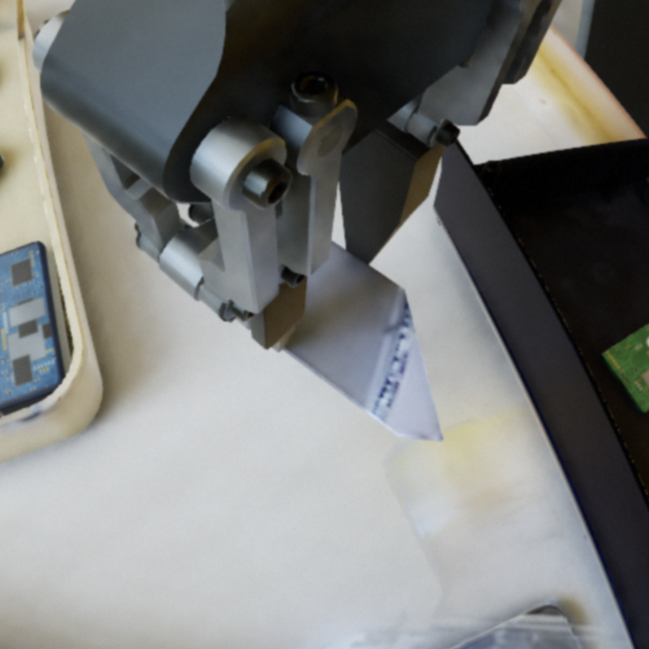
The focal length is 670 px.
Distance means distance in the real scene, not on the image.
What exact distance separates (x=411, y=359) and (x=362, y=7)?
0.377 feet

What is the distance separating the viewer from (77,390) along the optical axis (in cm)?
22.6

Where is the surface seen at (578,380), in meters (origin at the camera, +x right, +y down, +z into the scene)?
(0.081, 0.016, 0.206)

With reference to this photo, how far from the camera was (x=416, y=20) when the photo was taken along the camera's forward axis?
90mm

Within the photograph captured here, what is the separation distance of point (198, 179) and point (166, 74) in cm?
1.2

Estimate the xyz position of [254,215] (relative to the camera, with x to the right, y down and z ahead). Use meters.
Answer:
(-0.008, -0.013, 0.080)

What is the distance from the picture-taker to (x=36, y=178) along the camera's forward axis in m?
0.31

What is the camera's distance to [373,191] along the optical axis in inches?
6.53

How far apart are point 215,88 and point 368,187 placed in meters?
0.10

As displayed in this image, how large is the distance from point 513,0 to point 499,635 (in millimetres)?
194

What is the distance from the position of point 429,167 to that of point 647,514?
11.9cm

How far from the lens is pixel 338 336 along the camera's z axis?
184mm

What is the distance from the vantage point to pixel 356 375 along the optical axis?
0.18m

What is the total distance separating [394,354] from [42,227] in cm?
19.4

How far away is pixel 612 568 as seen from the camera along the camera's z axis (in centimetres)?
20.9

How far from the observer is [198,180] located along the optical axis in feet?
0.24

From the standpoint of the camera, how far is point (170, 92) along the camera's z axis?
6.7 centimetres

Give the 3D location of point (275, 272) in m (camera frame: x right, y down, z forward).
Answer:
(-0.007, -0.008, 0.099)
